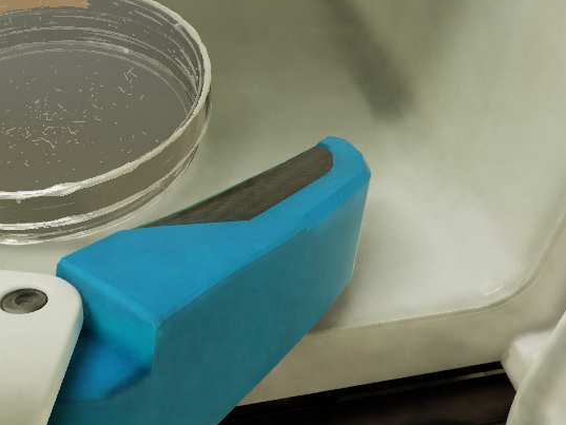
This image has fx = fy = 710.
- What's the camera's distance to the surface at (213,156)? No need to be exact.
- Roughly 22 centimetres
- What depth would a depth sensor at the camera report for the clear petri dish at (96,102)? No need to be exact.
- Roughly 19 centimetres
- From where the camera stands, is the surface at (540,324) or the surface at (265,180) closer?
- The surface at (265,180)
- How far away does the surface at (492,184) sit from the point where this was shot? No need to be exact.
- Roughly 19 centimetres
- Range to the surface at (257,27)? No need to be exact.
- Roughly 27 centimetres
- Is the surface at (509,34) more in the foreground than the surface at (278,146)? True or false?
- True
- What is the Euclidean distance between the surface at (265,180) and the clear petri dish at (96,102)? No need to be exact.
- Roughly 6 centimetres
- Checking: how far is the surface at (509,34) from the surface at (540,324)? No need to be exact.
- Roughly 8 centimetres
